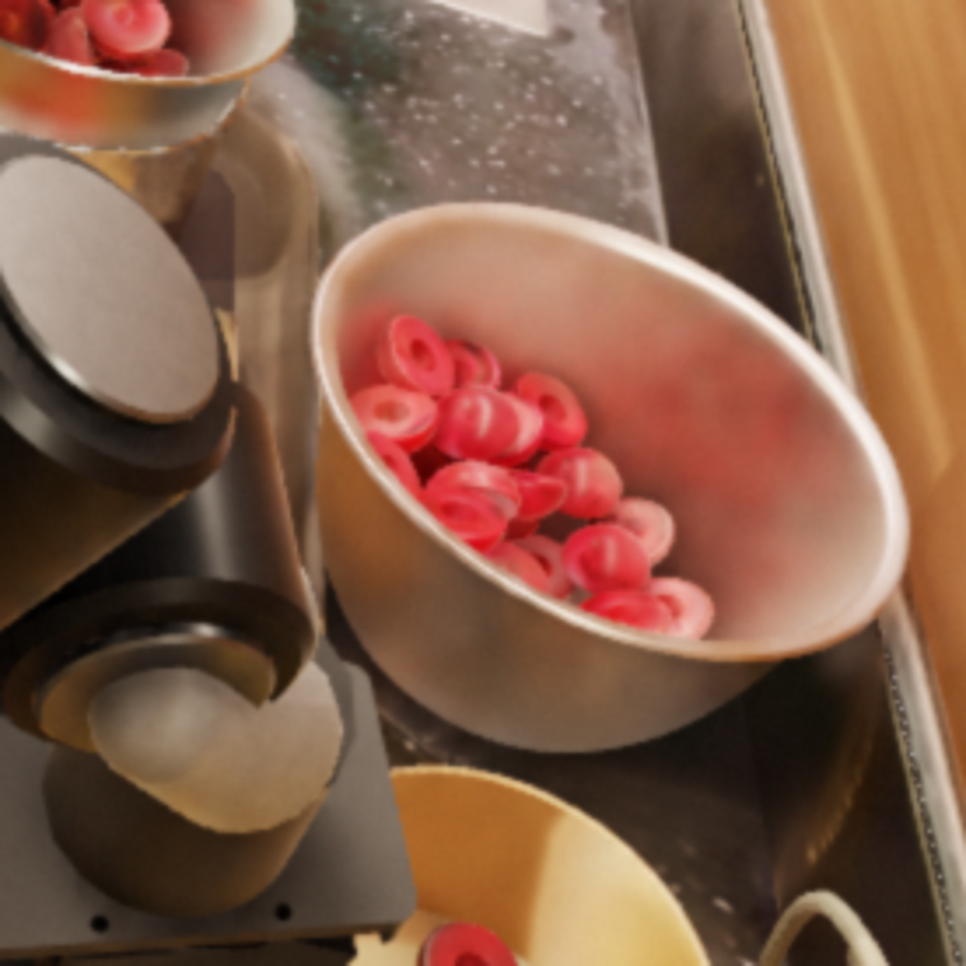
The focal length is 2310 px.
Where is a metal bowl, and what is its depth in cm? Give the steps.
Location: (726, 432)
Endpoints: (315, 485), (895, 462)
Span in the image = √((895 - 315)² + (485 - 462)²) = 580 px
Physical span ≈ 21.2 cm
Depth = focal length × physical span / span in the image = 2310 × 21.2 / 580 = 84.4 cm
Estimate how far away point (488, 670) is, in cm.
75.0
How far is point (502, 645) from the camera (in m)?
0.738
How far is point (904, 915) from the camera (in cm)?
72.7
